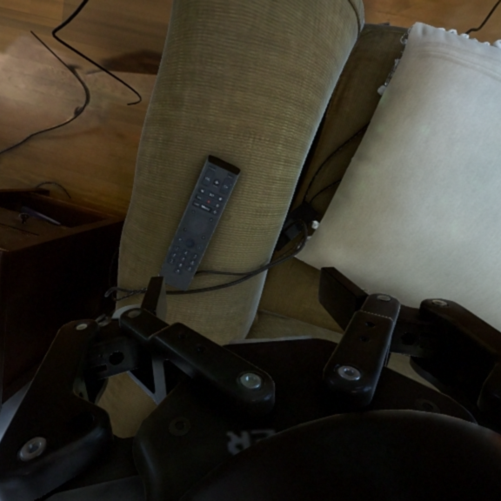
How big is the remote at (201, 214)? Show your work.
Real size ≈ 17.8 cm
Endpoints: (170, 285), (225, 161)
Size in pixels = sqrt((225 - 170)^2 + (285 - 161)^2) = 136 px
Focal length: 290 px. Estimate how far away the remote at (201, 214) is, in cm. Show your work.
Distance from the camera = focal length * real size / size in pixels = 290 * 17.8 / 136 = 38.0 cm
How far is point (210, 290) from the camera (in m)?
0.427
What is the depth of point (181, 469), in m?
0.059
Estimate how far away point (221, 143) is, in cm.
37.1
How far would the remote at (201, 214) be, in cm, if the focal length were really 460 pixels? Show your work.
Distance from the camera = focal length * real size / size in pixels = 460 * 17.8 / 136 = 60.2 cm
